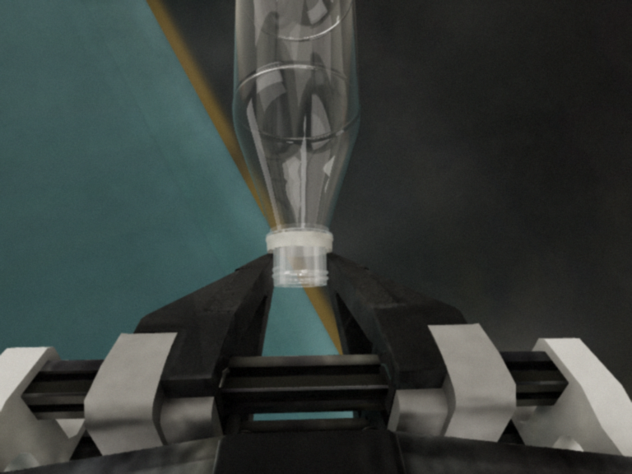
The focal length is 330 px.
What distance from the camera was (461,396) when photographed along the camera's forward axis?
0.230 feet

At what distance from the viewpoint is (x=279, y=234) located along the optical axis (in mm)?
144

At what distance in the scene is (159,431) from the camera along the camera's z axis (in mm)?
71

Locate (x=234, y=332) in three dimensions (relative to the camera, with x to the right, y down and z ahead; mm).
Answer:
(-22, 25, 89)

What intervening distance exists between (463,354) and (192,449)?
59mm

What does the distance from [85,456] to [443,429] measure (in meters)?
0.096

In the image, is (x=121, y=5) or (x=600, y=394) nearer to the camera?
(x=600, y=394)

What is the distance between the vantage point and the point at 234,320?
0.289ft

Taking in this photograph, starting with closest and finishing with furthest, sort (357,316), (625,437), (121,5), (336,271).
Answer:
(625,437), (357,316), (336,271), (121,5)

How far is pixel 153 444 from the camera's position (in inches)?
2.84

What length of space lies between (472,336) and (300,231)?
8.0 centimetres

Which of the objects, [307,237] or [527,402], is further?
[307,237]

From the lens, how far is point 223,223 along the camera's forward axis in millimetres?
354

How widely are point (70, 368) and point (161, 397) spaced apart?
0.029 m

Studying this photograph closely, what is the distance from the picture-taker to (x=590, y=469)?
0.061 metres

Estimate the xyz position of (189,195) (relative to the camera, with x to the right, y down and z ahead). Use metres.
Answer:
(-0.133, -0.044, 0.350)

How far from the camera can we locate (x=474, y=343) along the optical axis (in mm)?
80
